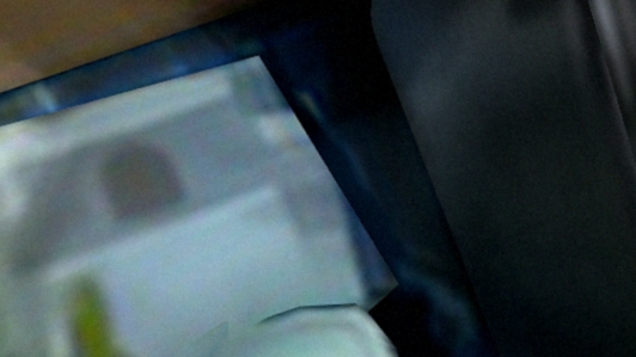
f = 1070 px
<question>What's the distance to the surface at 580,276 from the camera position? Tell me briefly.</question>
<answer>Maybe 11.9 centimeters.</answer>
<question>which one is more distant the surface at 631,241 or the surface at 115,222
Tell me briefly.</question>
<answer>The surface at 115,222 is the farther one.</answer>
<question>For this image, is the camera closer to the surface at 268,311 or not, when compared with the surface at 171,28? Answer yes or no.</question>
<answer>Yes</answer>
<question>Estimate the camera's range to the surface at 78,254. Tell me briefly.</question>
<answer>The depth is 14.7 centimeters.</answer>
